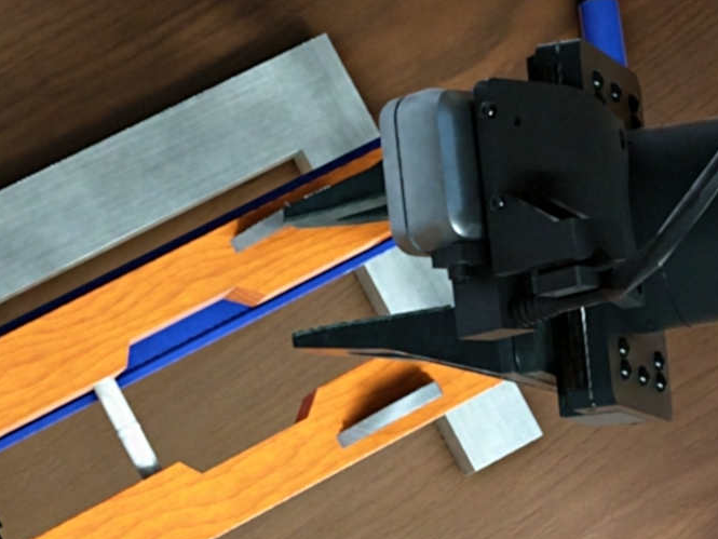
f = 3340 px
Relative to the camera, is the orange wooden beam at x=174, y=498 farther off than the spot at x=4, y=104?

no

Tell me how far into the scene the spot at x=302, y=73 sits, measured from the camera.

About 4.1 ft from the camera.

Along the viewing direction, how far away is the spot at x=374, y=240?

The spot at x=374, y=240 sits about 3.5 ft away.

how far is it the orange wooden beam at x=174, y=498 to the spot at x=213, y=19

0.9 ft

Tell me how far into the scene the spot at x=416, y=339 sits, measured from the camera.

3.1 ft, roughly.

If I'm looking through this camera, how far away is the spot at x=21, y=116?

It's roughly 4.0 ft from the lens.

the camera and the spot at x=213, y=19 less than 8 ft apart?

yes

